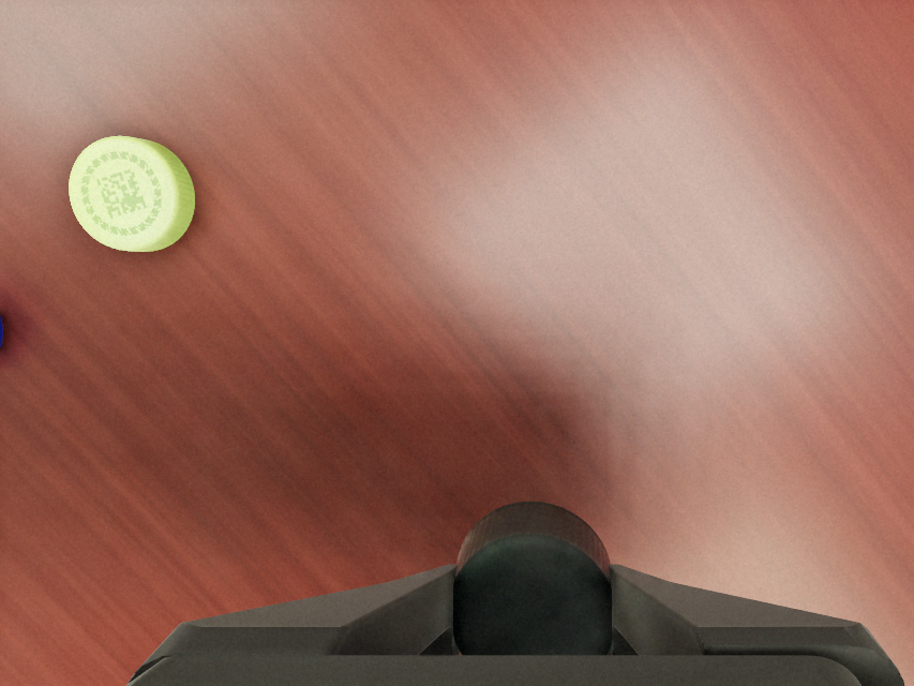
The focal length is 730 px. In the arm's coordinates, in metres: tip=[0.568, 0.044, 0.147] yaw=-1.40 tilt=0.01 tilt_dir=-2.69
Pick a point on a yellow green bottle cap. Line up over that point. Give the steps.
Yellow green bottle cap: at (154, 191)
Going straight down, the gripper lands at: (538, 471)
Offset right in the picture ~ -0.102 m
Offset up in the picture ~ 0.083 m
Picture right, in the arm's axes = (cos(yaw), sin(yaw)) = (cos(-1.40), sin(-1.40)) = (0.170, -0.985)
Picture up, in the arm's axes = (-sin(yaw), cos(yaw)) = (0.985, 0.170)
Move = offset right * picture right + offset up * picture up = -0.102 * (0.170, -0.985) + 0.083 * (0.985, 0.170) = (0.064, 0.115) m
New position = tip + move = (0.568, 0.044) + (0.064, 0.115) = (0.632, 0.159) m
Distance to move = sqrt(0.064**2 + 0.115**2) = 0.132 m
Already lined up (within 0.02 m)? 0.132 >= 0.02, so no
